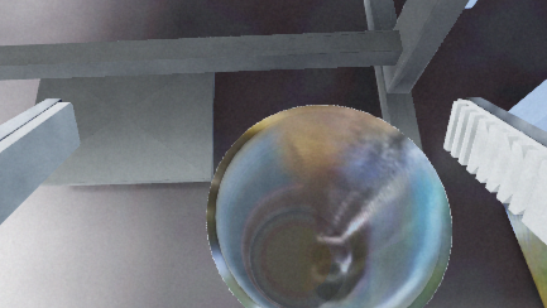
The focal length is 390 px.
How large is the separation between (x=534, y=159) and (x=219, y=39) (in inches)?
23.63

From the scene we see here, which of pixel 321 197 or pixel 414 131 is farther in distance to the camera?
pixel 414 131

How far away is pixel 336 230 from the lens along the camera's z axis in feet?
2.08

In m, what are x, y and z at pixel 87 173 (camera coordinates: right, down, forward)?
(-0.288, 0.031, 0.594)

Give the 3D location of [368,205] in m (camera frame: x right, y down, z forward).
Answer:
(0.115, 0.063, 0.490)

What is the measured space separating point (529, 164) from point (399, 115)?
644 millimetres

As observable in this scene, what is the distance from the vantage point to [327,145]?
43.4cm

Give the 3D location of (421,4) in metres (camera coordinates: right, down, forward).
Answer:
(0.200, -0.203, 0.552)

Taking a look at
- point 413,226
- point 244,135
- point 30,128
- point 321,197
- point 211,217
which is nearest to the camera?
point 30,128

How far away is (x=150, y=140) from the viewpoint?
0.62m

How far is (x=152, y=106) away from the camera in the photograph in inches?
25.20

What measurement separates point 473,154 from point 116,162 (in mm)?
589

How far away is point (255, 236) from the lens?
627 mm

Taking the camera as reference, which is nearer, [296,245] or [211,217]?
[211,217]

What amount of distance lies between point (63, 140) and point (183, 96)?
0.58 metres

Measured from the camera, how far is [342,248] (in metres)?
0.63

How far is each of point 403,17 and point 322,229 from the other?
1.151 feet

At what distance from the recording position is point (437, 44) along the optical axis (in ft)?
1.91

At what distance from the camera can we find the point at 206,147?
0.61 metres

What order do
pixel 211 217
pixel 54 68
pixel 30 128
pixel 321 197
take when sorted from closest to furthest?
1. pixel 30 128
2. pixel 211 217
3. pixel 321 197
4. pixel 54 68

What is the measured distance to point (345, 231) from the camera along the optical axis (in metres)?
0.60

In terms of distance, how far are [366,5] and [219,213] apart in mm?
616

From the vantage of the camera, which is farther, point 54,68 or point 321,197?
point 54,68
